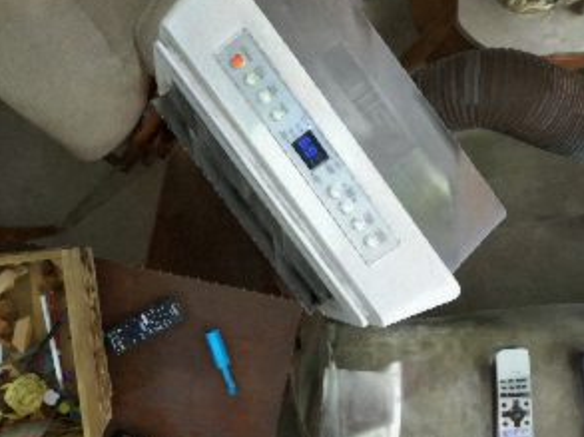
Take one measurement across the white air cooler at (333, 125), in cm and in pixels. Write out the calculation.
Real size ≈ 24.1 cm
Opposite edges: (251, 186), (406, 73)
Apparent size = √((406 - 251)² + (186 - 73)²) = 192 px
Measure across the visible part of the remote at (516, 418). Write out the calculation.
Real size ≈ 5.4 cm
Opposite edges: (492, 420), (531, 418)
Apparent size = √((531 - 492)² + (420 - 418)²) = 39 px
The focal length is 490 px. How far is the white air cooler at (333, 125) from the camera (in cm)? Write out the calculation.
Distance = focal length · real size / apparent size = 490 · 24.1 / 192 = 61.5 cm
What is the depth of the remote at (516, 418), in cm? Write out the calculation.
Distance = focal length · real size / apparent size = 490 · 5.4 / 39 = 67.8 cm
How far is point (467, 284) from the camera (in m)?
1.412
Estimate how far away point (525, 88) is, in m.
0.778
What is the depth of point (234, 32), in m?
0.567
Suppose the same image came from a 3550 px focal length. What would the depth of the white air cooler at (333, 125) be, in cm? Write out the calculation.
Distance = focal length · real size / apparent size = 3550 · 24.1 / 192 = 445.6 cm
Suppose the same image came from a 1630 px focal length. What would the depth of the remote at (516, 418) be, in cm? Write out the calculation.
Distance = focal length · real size / apparent size = 1630 · 5.4 / 39 = 225.7 cm
